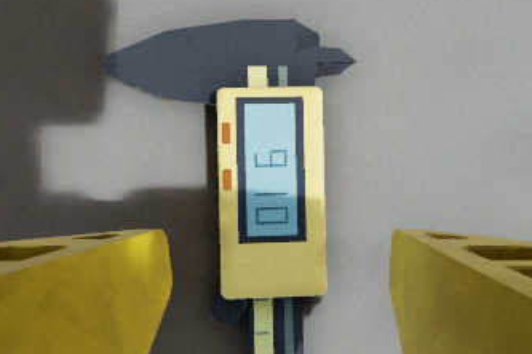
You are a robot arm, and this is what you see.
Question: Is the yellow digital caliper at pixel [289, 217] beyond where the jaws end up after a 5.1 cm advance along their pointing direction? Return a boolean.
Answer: False

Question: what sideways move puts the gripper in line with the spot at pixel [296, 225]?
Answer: Right 0.2 cm

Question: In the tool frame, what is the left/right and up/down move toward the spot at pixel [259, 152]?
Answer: Left 0.8 cm, up 1.2 cm

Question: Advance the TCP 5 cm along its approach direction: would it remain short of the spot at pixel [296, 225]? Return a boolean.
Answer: False

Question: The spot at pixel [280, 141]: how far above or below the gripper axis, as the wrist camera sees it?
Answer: Up 1.5 cm

